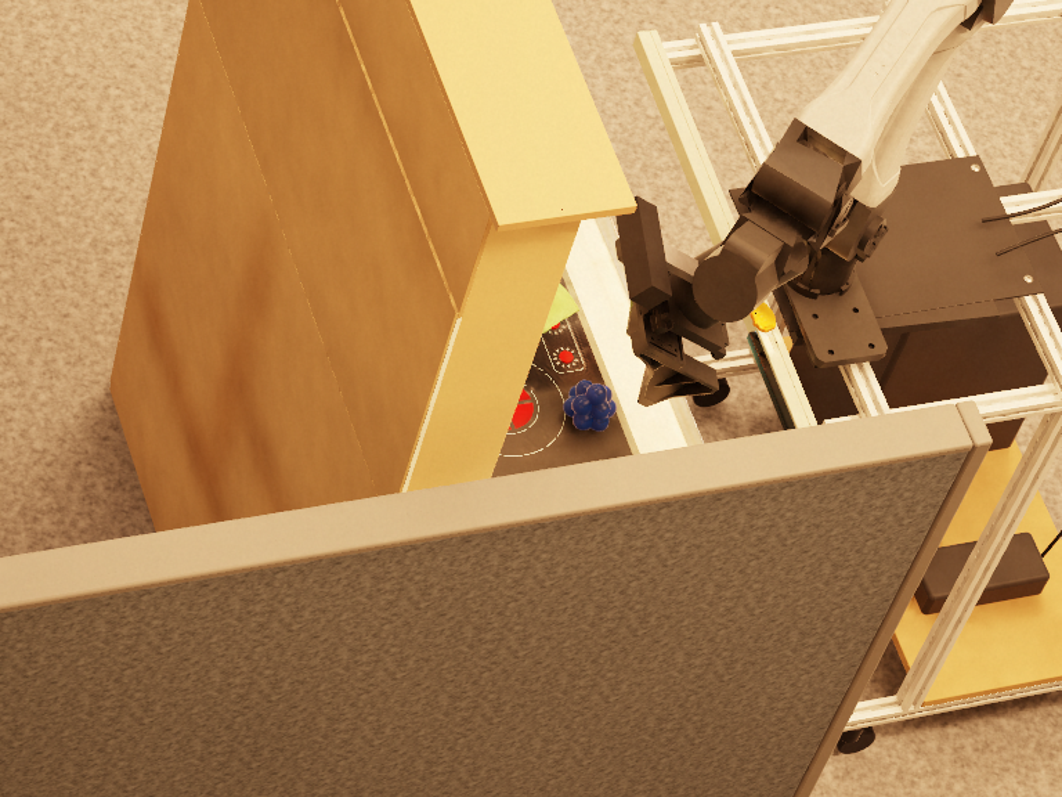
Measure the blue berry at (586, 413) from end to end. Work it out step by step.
Actual size ≈ 4.4 cm
Edge pixels: (579, 430), (600, 384)
Size in pixels = sqrt((600 - 579)^2 + (430 - 384)^2) = 51 px
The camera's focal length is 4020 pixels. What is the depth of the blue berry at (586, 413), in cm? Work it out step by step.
Distance from the camera = focal length * actual size / size in pixels = 4020 * 4.4 / 51 = 346.8 cm
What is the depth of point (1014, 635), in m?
4.133
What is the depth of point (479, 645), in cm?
326.8
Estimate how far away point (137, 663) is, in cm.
311.3
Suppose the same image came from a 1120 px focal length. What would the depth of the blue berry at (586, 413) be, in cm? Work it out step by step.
Distance from the camera = focal length * actual size / size in pixels = 1120 * 4.4 / 51 = 96.6 cm
